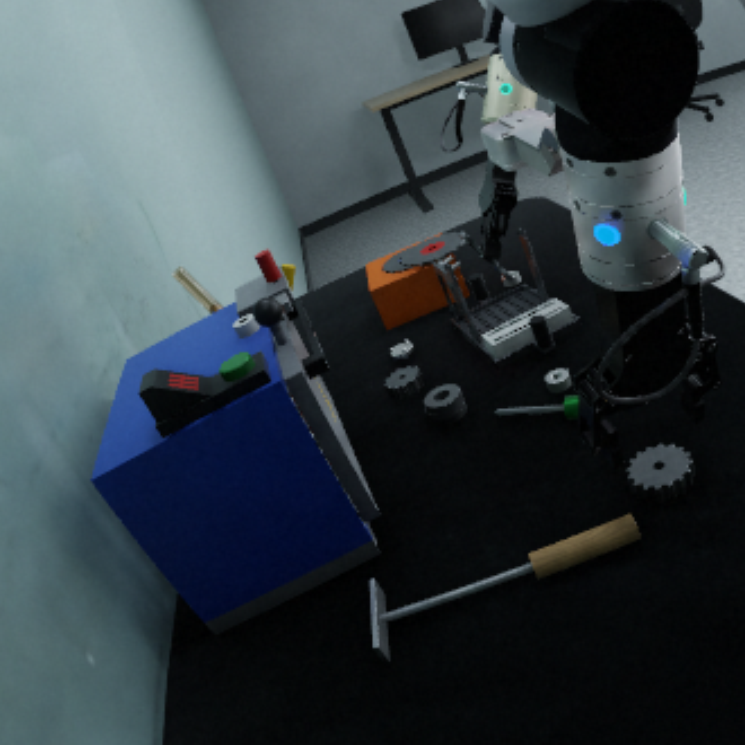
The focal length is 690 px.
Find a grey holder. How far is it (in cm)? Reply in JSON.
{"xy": [502, 328], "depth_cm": 70.9}
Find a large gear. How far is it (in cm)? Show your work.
Location: (664, 481)
Edge pixels: (627, 480), (692, 467)
Span in the image = sqrt((692 - 627)^2 + (480 - 467)^2) = 66 px
Actual span: about 4.6 cm
Distance from the camera = focal length * actual span / span in the image = 690 * 4.6 / 66 = 48.1 cm
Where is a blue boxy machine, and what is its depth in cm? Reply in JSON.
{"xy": [208, 441], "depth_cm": 42.5}
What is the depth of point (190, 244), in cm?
122.3
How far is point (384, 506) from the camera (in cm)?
55.7
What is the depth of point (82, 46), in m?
0.91
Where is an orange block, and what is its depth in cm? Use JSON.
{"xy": [400, 308], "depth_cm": 85.4}
